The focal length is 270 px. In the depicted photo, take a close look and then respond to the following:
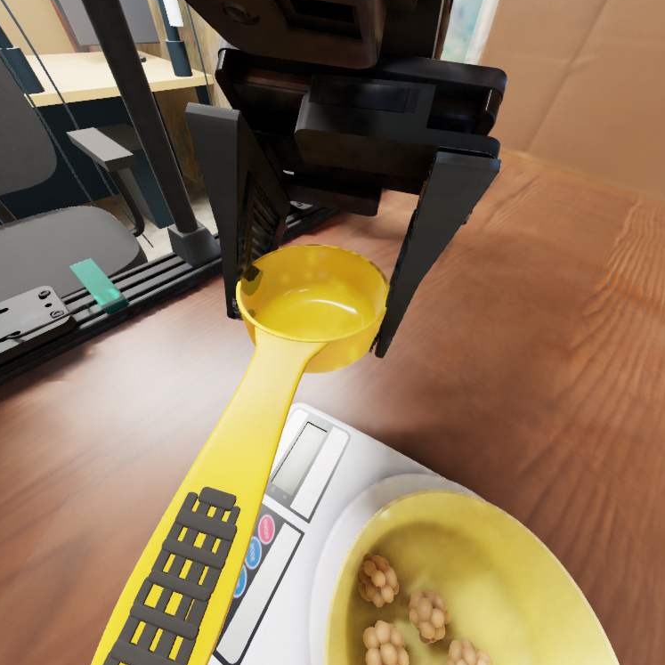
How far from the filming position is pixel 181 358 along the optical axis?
0.935 feet

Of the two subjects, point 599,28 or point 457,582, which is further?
point 599,28

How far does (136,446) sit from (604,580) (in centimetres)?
36.6

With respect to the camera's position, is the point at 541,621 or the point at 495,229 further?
the point at 495,229

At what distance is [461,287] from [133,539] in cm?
42.3

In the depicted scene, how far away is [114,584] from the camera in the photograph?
18.0 cm

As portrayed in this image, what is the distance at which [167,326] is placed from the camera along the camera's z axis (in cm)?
30.9

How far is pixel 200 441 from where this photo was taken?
0.236 m

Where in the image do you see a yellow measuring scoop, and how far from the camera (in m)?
(165,605), 0.055 m

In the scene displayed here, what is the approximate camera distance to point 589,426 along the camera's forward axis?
0.862 ft

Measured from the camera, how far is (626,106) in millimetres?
544

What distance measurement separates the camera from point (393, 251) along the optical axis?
0.419 m

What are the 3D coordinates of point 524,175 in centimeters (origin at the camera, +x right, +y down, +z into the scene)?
(44.8, -36.6, 62.8)

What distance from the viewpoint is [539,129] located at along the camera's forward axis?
648 mm

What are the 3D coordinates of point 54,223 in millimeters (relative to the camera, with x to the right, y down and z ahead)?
(-869, -341, 849)

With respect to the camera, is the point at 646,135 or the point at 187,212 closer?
the point at 187,212

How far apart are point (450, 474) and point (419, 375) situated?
94 millimetres

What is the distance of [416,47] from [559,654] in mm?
257
